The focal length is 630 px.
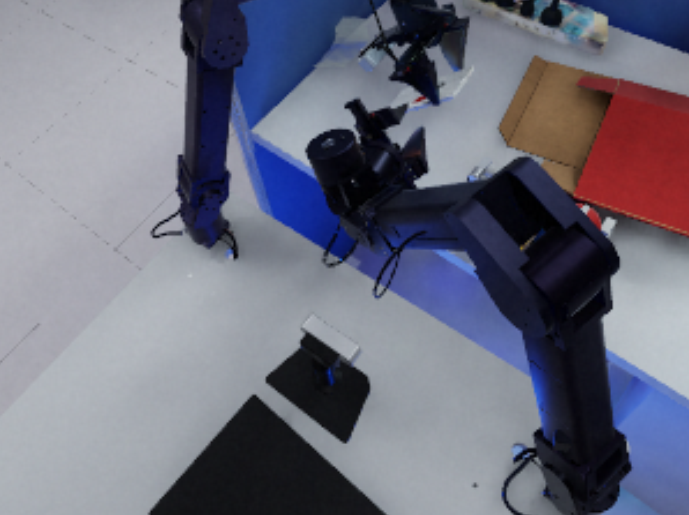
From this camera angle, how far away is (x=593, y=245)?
0.508 m

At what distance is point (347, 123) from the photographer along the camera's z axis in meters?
1.106

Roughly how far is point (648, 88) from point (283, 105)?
24.33 inches

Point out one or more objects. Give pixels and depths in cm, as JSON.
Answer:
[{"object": "red box", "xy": [664, 153], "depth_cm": 95.2}, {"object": "socket strip", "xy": [576, 33], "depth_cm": 112.6}]

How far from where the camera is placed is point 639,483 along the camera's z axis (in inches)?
55.98

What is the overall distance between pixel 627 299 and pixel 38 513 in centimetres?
82.7

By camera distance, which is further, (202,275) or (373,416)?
(202,275)

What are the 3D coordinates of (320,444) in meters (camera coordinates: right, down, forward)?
(-0.037, 0.232, 0.846)

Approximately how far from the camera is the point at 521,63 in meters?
1.146

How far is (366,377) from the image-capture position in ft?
2.883

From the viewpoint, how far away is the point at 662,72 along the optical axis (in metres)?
1.113

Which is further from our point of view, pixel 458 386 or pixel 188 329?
pixel 188 329

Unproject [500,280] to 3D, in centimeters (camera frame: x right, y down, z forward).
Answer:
(11.7, 1.4, 51.0)

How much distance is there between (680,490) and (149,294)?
3.442ft

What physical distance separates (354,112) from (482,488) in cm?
48.0

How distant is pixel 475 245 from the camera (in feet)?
1.665

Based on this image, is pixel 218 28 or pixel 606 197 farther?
pixel 606 197

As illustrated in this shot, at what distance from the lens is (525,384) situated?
87.0 centimetres
